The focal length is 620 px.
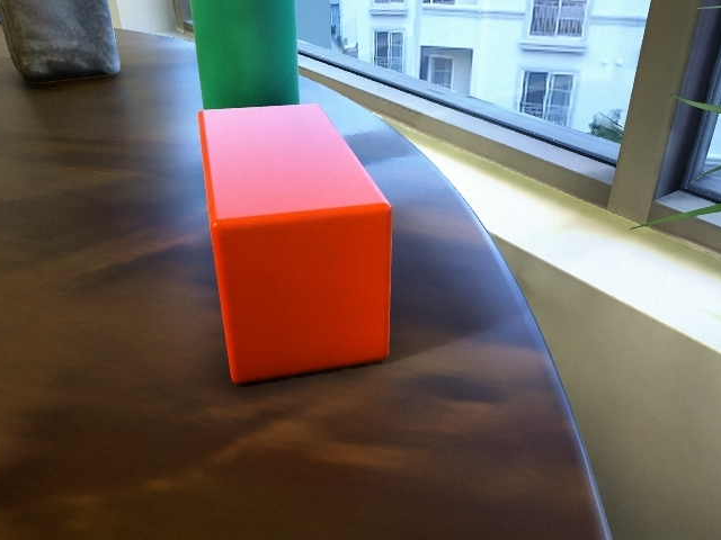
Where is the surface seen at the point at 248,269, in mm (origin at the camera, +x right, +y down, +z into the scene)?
(-17, 0, 96)

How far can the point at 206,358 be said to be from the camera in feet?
0.374

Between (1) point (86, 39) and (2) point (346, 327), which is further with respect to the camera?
(1) point (86, 39)

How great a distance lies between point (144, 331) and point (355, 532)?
0.200 ft

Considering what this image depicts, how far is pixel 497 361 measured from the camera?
0.113 meters

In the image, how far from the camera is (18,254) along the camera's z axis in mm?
147

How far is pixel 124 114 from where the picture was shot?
24.3 centimetres

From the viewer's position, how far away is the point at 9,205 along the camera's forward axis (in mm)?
170

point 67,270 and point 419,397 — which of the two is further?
point 67,270

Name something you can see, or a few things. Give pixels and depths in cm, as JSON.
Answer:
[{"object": "red block", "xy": [275, 252], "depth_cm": 9.6}]

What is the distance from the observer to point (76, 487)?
8.9 centimetres

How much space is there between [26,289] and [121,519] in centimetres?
6.9

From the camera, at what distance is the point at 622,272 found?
529 mm

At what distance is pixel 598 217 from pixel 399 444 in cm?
58.2

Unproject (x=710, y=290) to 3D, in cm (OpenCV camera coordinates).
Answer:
(29.0, 1.7, 50.2)

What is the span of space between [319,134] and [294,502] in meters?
0.072

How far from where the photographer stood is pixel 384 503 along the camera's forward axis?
0.086m

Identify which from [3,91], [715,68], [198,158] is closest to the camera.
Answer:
[198,158]
